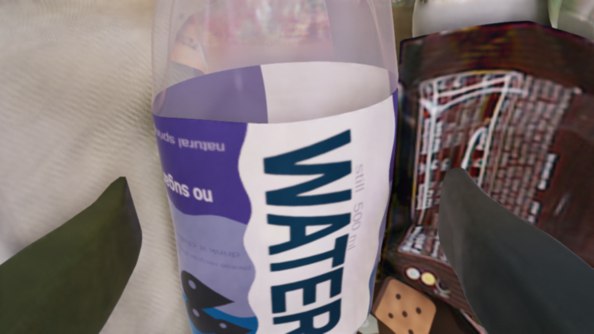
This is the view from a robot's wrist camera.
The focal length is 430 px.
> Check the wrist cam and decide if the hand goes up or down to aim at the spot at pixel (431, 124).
Up.
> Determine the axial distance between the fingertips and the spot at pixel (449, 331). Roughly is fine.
2 cm.
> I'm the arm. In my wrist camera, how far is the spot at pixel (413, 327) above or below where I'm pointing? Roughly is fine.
Down by 7 cm.
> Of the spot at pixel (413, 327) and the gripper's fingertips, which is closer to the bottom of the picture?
The spot at pixel (413, 327).
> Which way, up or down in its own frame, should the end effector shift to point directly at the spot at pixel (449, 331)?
Down.
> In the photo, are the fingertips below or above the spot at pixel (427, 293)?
Above.
